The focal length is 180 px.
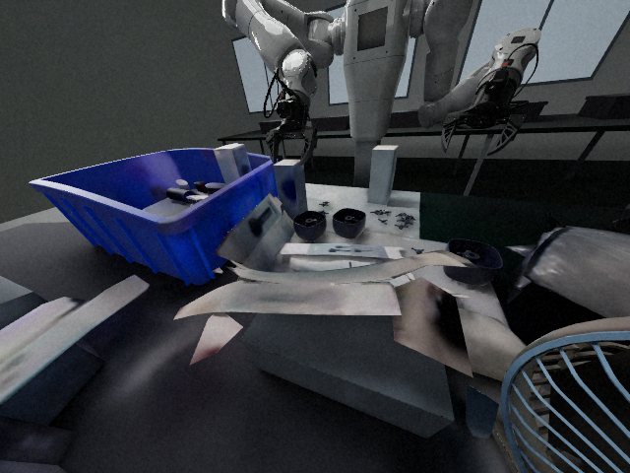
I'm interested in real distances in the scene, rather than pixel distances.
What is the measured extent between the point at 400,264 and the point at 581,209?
0.77 metres

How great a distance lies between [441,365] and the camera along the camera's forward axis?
0.625ft

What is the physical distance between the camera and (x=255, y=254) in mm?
427

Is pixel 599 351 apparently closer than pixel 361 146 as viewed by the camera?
Yes

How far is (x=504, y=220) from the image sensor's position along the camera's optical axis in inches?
21.22

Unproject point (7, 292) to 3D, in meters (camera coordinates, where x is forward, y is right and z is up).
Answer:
(0.329, -0.553, -0.100)

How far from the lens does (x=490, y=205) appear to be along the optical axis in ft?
2.01

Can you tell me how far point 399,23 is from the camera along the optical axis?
21.87 inches

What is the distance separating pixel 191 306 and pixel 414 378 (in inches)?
10.50

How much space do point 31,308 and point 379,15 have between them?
3.610ft

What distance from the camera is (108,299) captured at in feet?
1.00

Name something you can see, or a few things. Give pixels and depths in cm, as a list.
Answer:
- flattened carton (271, 234): 48.5 cm

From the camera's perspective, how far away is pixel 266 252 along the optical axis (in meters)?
0.46

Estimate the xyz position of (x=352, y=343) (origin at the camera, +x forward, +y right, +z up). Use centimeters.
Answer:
(21.5, 4.5, -12.5)

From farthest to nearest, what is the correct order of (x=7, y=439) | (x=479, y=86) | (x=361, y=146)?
1. (x=361, y=146)
2. (x=479, y=86)
3. (x=7, y=439)

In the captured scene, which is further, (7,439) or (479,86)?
(479,86)

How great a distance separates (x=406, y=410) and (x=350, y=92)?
898mm

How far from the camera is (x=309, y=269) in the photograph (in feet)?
1.34
